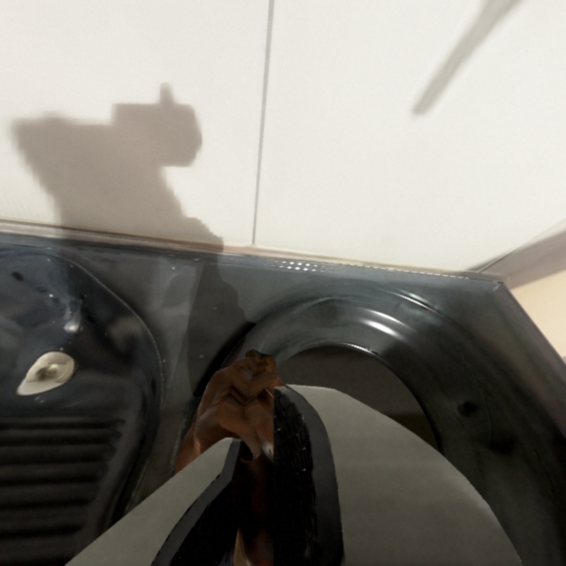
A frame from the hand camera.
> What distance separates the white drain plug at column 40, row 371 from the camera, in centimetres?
31.5 cm or so.
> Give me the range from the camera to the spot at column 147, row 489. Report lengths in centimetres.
I'd estimate 17.3 cm.
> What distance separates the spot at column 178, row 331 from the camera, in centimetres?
It's about 25.1 cm away.
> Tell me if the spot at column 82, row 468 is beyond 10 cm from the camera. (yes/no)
yes
